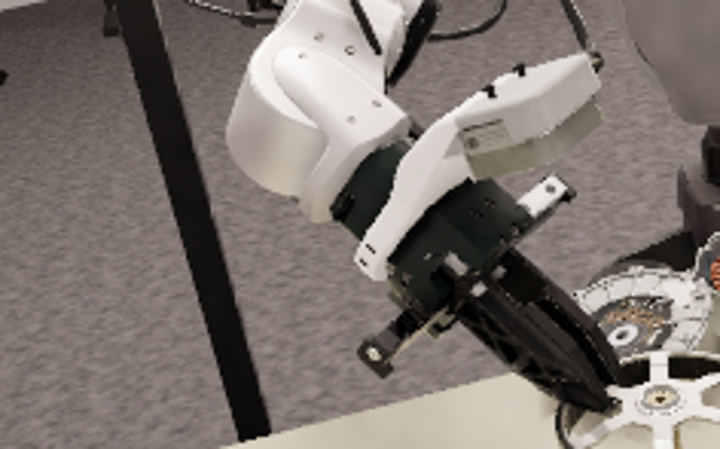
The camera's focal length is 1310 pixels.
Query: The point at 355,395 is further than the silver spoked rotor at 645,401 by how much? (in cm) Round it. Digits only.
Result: 174
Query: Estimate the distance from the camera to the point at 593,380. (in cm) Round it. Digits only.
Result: 52
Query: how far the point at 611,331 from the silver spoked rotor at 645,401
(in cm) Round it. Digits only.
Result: 15
